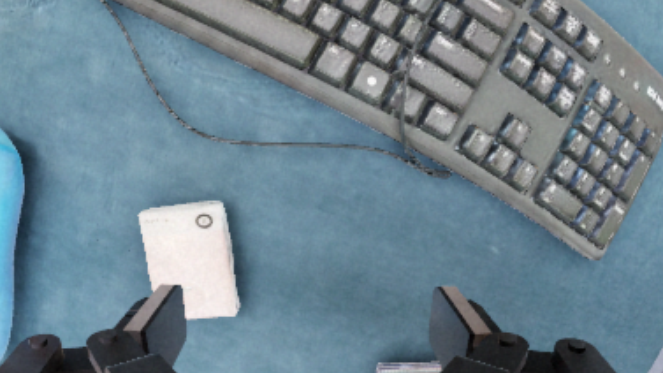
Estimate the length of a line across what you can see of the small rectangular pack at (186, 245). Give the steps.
Physical span ≈ 7.4 cm
Edges: (181, 204), (196, 318)
Span in pixels = √((196 − 181)² + (318 − 204)²) = 115 px
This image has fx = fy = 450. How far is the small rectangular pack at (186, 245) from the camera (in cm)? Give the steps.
Depth = focal length × physical span ÷ span in pixels = 450 × 7.4 ÷ 115 = 29.0 cm
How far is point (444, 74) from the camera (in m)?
0.24
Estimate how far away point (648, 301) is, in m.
0.31
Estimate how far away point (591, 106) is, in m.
0.25
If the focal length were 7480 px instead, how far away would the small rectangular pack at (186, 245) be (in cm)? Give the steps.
Depth = focal length × physical span ÷ span in pixels = 7480 × 7.4 ÷ 115 = 481.3 cm
